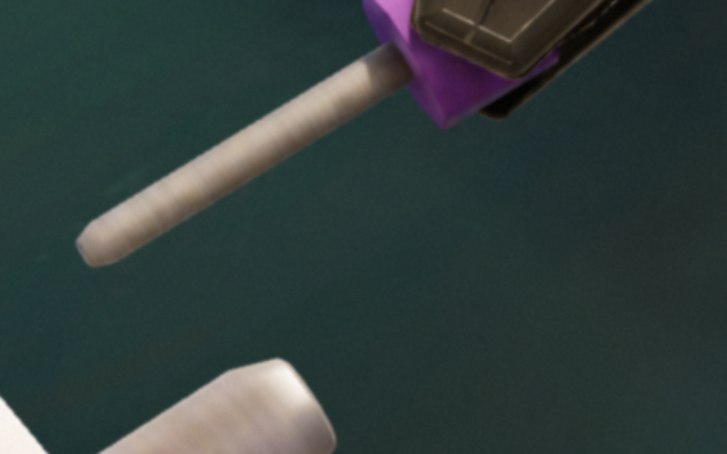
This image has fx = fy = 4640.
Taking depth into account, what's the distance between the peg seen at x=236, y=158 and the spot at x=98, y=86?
274 millimeters.
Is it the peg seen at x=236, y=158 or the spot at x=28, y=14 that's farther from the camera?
The spot at x=28, y=14.
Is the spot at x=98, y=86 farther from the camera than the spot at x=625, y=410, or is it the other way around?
The spot at x=98, y=86.
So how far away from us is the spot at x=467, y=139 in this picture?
802 millimeters.
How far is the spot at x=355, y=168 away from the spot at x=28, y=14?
111 millimeters.
